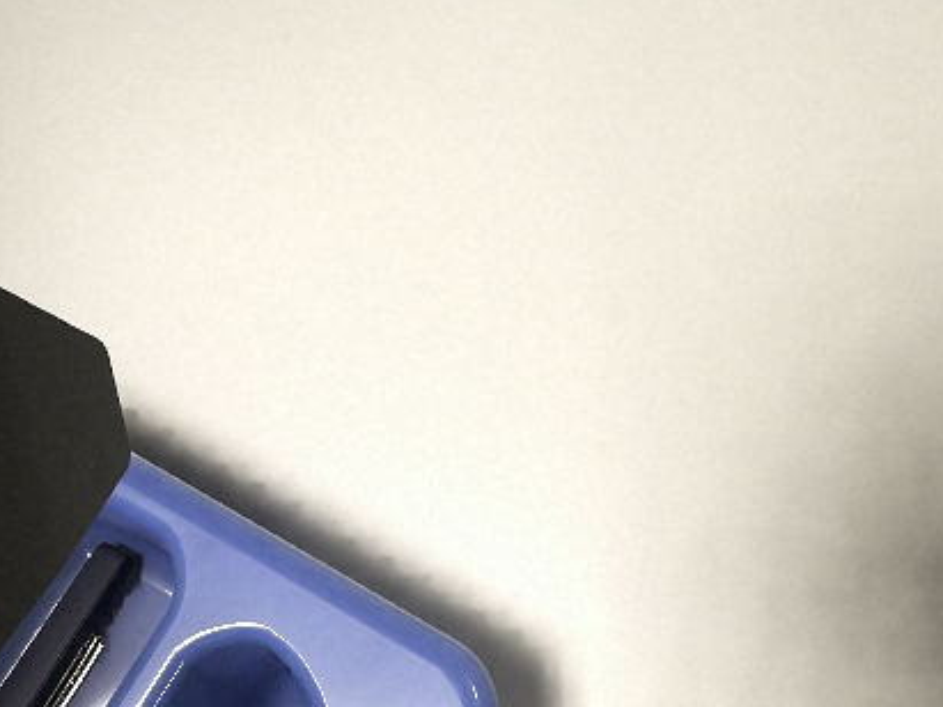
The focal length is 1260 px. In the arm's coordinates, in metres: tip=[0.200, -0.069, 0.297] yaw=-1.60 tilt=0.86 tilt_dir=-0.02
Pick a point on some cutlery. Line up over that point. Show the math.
Cutlery: pixel (49, 655)
Where the gripper would land: (637, 681)
Offset right in the image ≈ -0.147 m
Offset up in the image ≈ 0.005 m
Image right, in the arm's axes = (cos(yaw), sin(yaw)) = (cos(-1.60), sin(-1.60)) = (-0.029, -1.000)
Image up, in the arm's axes = (-sin(yaw), cos(yaw)) = (1.000, -0.029)
Move = offset right × image right + offset up × image up = -0.147 × (-0.029, -1.000) + 0.005 × (1.000, -0.029) = (0.009, 0.147) m
New position = tip + move = (0.200, -0.069) + (0.009, 0.147) = (0.209, 0.078) m
Length of the move = √(0.009² + 0.147²) = 0.147 m
Already lined up (within 0.02 m)? 0.147 ≥ 0.02, so no
